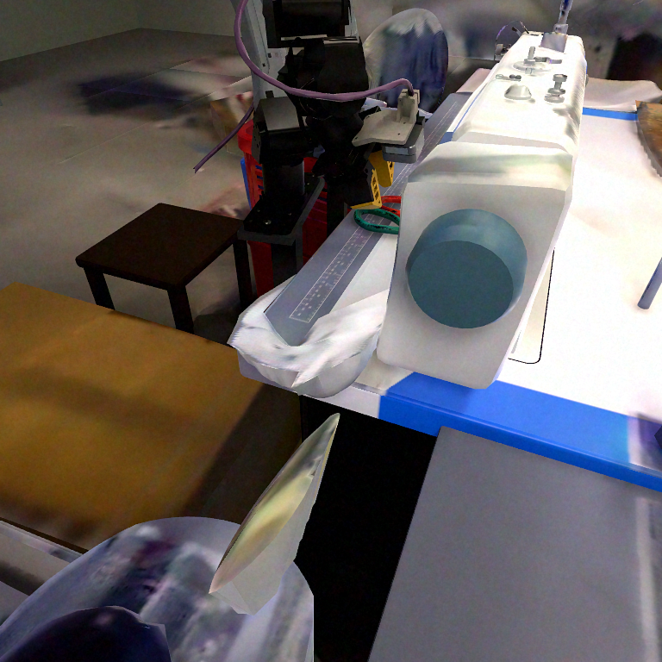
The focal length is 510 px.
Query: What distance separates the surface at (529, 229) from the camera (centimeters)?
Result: 32.8
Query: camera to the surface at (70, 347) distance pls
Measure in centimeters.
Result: 84.8
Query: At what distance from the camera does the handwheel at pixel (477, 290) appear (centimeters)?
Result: 31.8
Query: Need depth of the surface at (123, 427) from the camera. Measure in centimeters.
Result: 72.5
